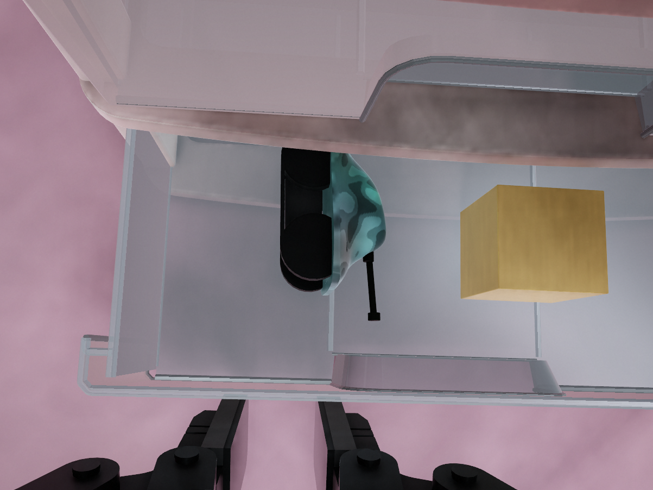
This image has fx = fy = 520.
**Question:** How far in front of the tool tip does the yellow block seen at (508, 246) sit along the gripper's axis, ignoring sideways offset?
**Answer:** approx. 1.6 cm

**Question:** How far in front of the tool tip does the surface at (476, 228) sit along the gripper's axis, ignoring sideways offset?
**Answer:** approx. 3.5 cm

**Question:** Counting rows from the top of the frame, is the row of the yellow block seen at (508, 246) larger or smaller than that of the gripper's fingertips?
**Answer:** smaller

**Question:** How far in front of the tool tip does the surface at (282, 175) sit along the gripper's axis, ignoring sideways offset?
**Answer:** approx. 2.1 cm

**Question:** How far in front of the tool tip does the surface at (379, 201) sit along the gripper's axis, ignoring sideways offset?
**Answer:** approx. 2.7 cm

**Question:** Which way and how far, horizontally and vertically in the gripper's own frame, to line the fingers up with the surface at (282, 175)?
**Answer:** 0.1 cm right, 7.4 cm up

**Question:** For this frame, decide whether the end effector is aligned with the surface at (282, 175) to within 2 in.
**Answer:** nope

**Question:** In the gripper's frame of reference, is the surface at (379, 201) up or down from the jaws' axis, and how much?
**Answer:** 6.6 cm up

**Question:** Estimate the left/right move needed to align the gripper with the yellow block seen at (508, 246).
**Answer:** 6.9 cm right

